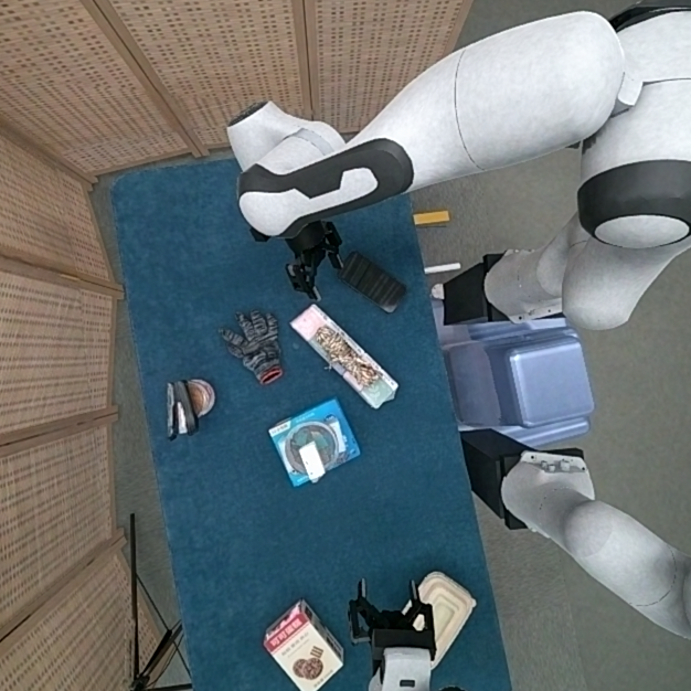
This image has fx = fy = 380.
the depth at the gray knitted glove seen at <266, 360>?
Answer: About 91.1 cm.
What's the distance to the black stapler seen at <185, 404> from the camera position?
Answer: About 83.5 cm.
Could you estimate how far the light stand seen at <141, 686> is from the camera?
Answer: About 126.6 cm.
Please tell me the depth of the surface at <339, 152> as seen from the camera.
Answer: About 38.3 cm.
